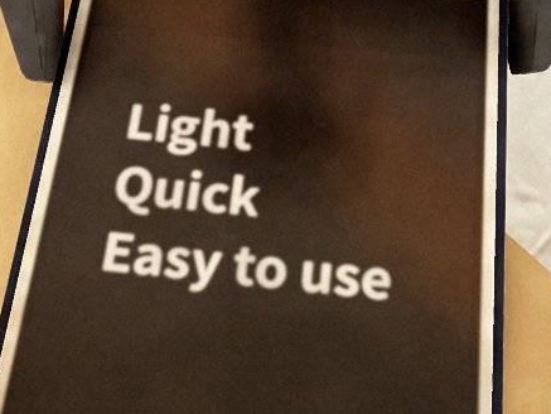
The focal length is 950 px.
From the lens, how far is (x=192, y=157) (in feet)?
0.491

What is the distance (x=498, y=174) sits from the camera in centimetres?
15.0

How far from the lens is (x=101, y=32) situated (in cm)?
15.8

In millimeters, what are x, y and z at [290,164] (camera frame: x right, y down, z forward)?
(2, -7, 149)

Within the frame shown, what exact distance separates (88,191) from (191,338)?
0.029 metres

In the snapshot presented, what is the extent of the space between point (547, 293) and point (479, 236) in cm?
5.1

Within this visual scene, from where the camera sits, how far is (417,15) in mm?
159

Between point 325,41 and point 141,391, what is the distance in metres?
0.064

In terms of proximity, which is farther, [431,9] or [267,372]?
[431,9]

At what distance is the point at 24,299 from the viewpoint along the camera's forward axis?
141mm

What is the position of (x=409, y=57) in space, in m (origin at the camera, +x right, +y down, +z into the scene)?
(0.022, -0.025, 0.156)

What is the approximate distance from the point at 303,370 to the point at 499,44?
6.4 cm

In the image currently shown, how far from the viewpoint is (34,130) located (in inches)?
7.91

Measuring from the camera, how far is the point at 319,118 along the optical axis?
0.152 m

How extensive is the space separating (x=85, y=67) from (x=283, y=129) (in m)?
0.034

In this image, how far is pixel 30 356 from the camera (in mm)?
138

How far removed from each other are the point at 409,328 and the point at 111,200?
4.9cm

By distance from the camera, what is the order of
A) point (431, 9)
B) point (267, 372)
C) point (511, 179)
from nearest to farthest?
point (267, 372)
point (431, 9)
point (511, 179)

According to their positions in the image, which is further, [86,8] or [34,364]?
[86,8]

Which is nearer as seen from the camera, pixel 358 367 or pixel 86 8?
pixel 358 367

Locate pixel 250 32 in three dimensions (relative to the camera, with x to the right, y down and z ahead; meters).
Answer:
(-0.004, -0.029, 0.158)

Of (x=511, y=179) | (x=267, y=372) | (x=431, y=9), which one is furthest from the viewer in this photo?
(x=511, y=179)

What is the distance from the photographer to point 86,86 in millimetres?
154
